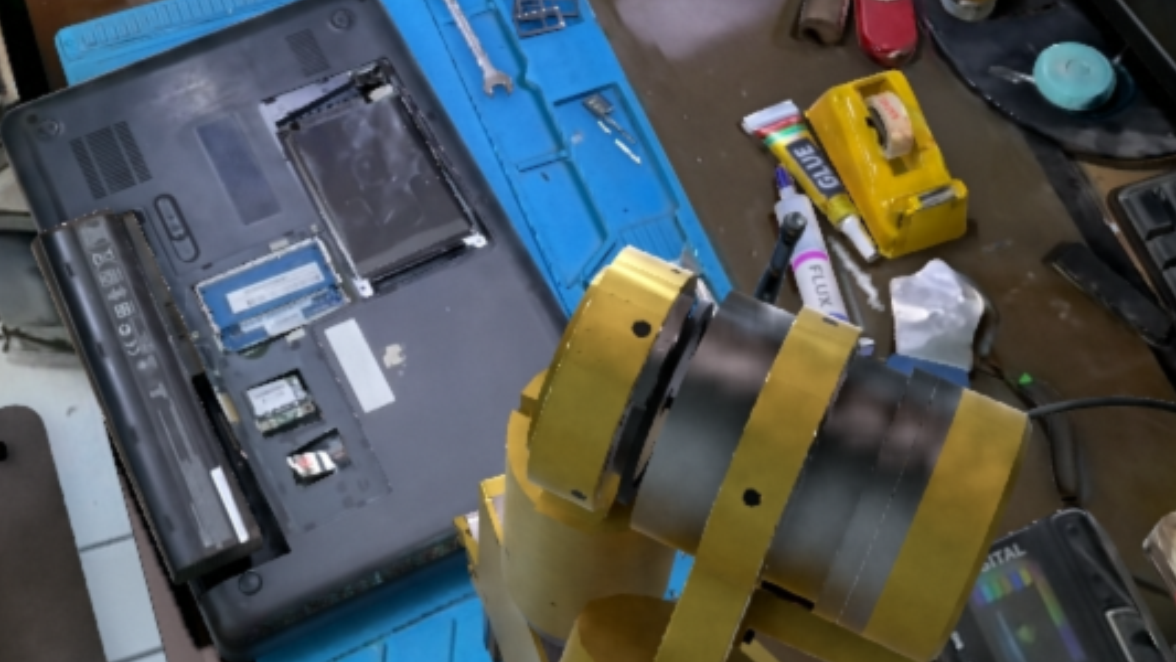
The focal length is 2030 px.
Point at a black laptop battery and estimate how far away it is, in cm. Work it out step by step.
Position in the image: (144, 338)
Endpoints: (101, 412), (205, 368)
Span in the image = √((205 - 101)² + (412 - 368)²) = 113 px
Physical span ≈ 5.6 cm
Distance = focal length · physical span / span in the image = 2030 · 5.6 / 113 = 100.6 cm
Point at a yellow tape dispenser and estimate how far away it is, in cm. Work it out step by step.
Position in the image: (903, 148)
Endpoints: (849, 84), (936, 244)
Span in the image = √((936 - 849)² + (244 - 84)²) = 182 px
Physical span ≈ 9.8 cm
Distance = focal length · physical span / span in the image = 2030 · 9.8 / 182 = 109.3 cm
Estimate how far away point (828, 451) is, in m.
0.454
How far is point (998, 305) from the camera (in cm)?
108.1
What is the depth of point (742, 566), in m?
0.461
